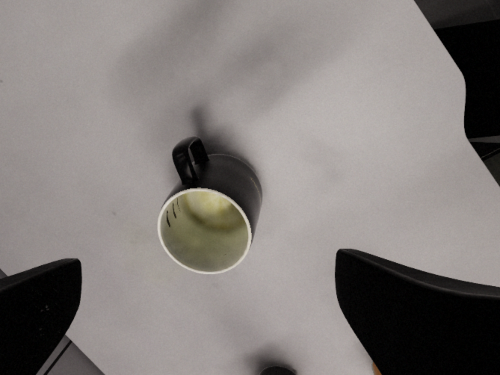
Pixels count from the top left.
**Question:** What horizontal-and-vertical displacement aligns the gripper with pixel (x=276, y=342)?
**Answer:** Right 7.7 cm, down 21.0 cm

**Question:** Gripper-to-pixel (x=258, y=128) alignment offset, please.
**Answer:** Right 4.5 cm, up 6.8 cm

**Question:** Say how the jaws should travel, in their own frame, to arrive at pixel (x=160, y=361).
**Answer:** Left 8.5 cm, down 27.2 cm, forward 29.4 cm

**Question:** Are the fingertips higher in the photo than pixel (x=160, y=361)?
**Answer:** Yes

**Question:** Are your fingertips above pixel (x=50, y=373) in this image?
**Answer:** Yes

